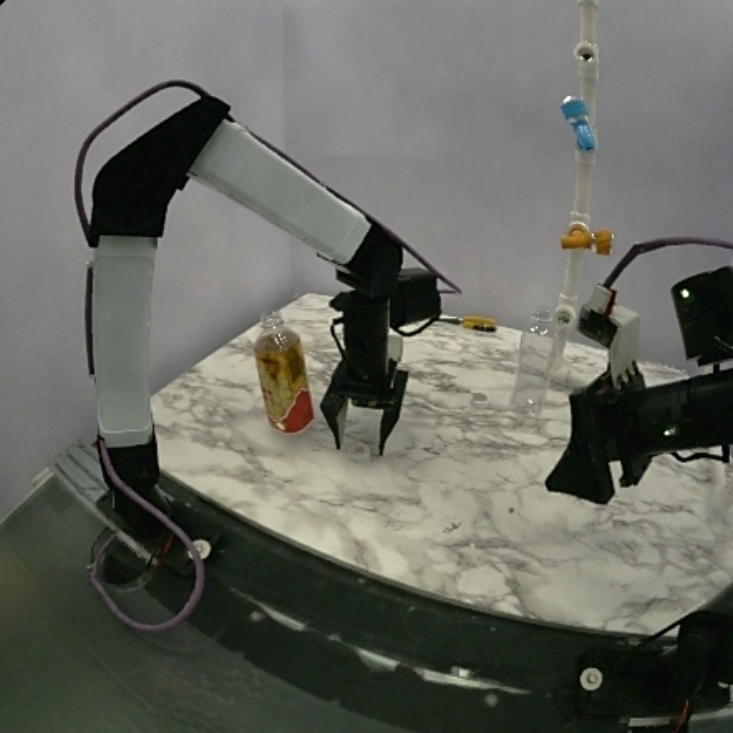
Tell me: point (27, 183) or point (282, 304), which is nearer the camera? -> point (27, 183)
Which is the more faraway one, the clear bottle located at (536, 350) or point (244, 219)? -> point (244, 219)
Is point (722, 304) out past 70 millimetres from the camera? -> Yes.
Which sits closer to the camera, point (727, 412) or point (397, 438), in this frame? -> point (727, 412)
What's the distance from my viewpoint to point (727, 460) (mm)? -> 165
